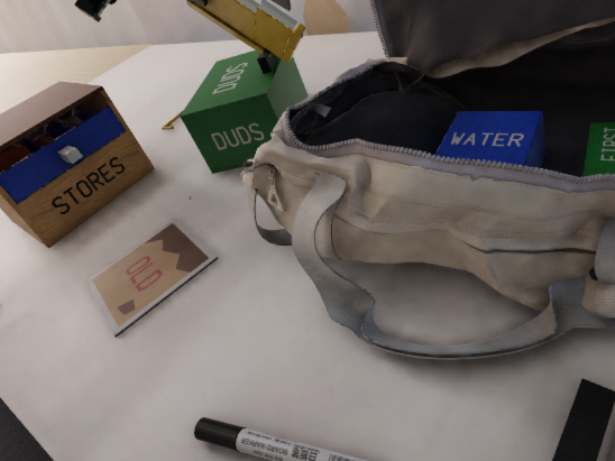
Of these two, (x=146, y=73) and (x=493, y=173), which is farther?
(x=146, y=73)

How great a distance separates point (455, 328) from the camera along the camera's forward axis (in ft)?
1.174

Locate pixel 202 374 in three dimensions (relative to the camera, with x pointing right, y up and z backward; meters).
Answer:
(-0.082, -0.110, -0.414)

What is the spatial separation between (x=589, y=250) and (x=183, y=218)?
437mm

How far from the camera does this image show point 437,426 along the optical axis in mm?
316

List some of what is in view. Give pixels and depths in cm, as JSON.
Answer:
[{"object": "flat rectangular panel", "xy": [180, 260], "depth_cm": 53.0}]

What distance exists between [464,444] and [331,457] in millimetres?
79

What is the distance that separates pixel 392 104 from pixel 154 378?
0.326m

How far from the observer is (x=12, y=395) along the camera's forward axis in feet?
1.563

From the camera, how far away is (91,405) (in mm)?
433

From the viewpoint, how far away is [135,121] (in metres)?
0.906

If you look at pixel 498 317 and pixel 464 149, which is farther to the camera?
pixel 464 149

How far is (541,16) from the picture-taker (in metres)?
0.391

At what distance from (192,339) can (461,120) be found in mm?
318

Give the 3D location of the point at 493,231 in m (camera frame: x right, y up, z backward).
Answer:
(0.121, 0.000, -0.311)

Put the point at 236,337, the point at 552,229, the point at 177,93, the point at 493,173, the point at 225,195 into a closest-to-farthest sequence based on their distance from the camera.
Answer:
1. the point at 493,173
2. the point at 552,229
3. the point at 236,337
4. the point at 225,195
5. the point at 177,93

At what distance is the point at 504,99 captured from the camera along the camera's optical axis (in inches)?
21.15

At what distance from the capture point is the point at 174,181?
67.5 cm
